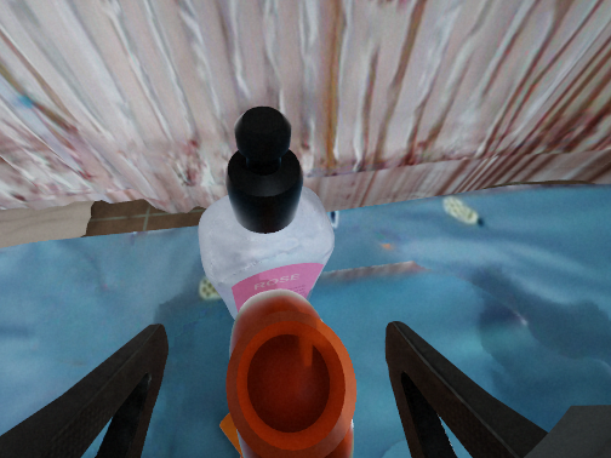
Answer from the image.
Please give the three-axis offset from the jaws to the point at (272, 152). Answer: 0.1cm left, 6.2cm up and 2.1cm forward from the fingertips.
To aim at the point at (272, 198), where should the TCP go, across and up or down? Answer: Move the gripper 0.1cm left and 4.3cm up.
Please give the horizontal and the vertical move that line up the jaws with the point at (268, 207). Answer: Slide 0.3cm left and 3.9cm up.
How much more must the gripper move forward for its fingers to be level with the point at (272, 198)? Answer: 2.6cm from the fingertips.
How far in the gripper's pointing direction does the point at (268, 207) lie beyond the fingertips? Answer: 2.7cm along the approach axis.
